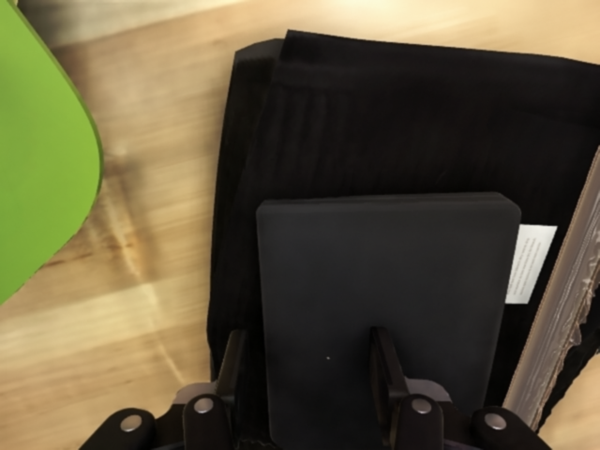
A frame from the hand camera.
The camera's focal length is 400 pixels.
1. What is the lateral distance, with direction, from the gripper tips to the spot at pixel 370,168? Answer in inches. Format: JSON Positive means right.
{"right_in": 1}
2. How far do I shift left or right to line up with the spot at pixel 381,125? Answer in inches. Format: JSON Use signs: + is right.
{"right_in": 1}
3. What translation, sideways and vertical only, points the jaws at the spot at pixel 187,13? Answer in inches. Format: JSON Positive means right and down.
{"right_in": -2, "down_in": -5}
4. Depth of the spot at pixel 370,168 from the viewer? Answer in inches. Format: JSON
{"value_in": 6}
